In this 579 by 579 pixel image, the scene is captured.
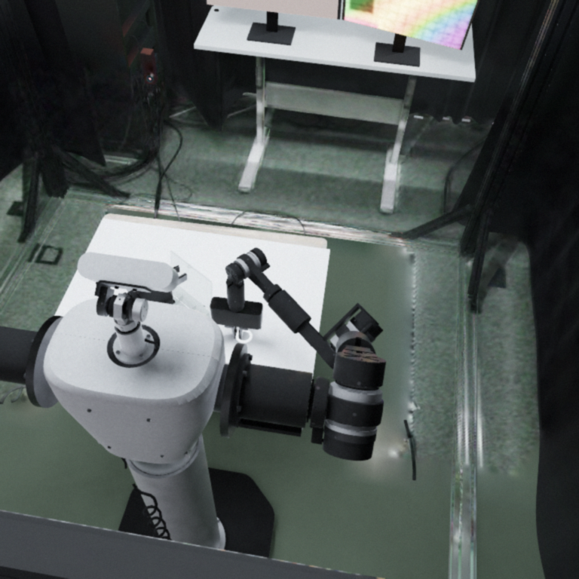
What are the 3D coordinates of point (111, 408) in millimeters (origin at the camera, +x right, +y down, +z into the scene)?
(-300, 202, 1014)

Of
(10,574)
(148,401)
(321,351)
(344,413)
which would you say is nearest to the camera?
(10,574)

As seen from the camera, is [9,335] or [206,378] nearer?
[206,378]

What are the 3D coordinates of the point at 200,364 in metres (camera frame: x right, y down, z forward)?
(-0.153, 0.129, 1.034)

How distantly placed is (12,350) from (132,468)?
391mm

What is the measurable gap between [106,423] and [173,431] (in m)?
0.120

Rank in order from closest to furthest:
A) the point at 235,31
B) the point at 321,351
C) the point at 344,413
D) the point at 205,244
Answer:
the point at 344,413 → the point at 321,351 → the point at 205,244 → the point at 235,31

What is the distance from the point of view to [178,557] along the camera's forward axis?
14.5 centimetres

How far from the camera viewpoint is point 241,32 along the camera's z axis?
2.708m

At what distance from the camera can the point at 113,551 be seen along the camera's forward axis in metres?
0.145

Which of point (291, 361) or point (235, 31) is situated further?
point (235, 31)

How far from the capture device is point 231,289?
1.596 m

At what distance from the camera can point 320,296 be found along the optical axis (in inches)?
75.46

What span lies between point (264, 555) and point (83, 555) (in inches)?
78.49

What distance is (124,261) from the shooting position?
0.957 m

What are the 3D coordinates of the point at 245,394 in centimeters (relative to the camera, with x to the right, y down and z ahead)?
(-7.9, 18.8, 107.3)

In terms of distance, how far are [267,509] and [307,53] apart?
1.882 metres

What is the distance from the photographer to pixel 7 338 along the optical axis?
1.118 meters

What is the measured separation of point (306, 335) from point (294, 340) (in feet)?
0.988

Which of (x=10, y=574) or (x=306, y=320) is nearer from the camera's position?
(x=10, y=574)

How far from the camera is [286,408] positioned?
3.508 feet

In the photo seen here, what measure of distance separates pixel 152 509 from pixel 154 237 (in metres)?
0.919

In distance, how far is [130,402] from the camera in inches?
39.16
